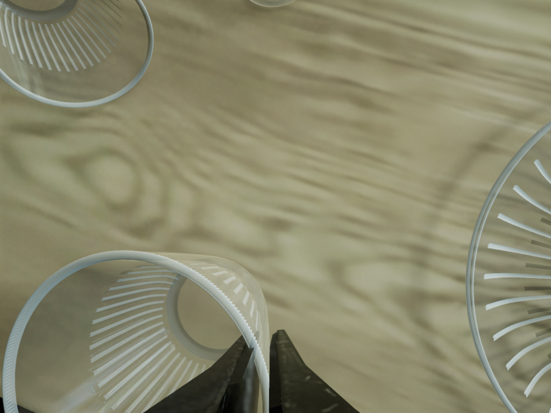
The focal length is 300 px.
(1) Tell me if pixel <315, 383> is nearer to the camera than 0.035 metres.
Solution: no
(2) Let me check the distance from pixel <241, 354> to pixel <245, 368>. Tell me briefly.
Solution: Pixel <241, 354> and pixel <245, 368> sit about 0.015 metres from each other.
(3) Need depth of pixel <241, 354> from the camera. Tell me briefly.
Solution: The z-distance from the camera to pixel <241, 354> is 0.082 metres.
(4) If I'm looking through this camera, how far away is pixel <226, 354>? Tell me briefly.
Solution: From the lens, pixel <226, 354> is about 0.082 metres away.
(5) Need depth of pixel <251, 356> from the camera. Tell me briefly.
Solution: Pixel <251, 356> appears at a camera distance of 0.076 metres.
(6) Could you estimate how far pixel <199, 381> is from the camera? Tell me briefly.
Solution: The estimated depth of pixel <199, 381> from the camera is 0.064 metres.
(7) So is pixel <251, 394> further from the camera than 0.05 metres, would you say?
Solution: yes
